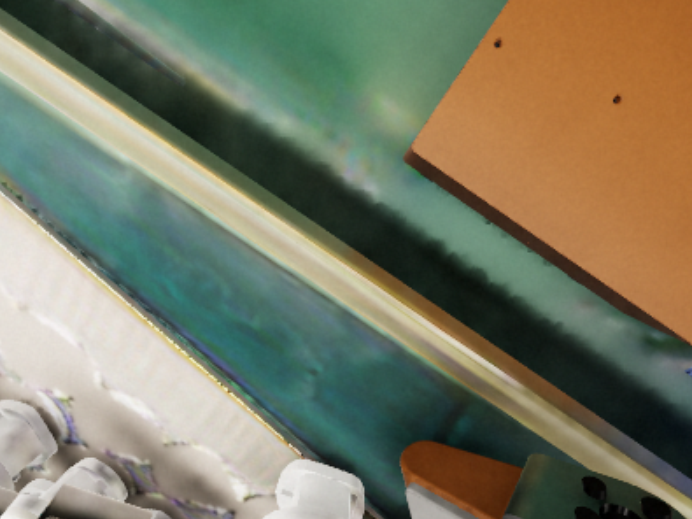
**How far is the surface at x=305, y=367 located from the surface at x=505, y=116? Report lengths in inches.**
Straight line: 19.5 in.

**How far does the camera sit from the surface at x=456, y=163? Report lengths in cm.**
I'd estimate 47.5 cm.

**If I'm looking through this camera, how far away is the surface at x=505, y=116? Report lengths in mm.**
About 458 mm.

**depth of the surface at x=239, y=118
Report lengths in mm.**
781 mm, roughly.

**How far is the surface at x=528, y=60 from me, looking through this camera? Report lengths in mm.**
443 mm from the camera.

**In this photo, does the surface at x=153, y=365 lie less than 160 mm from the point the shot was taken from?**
yes

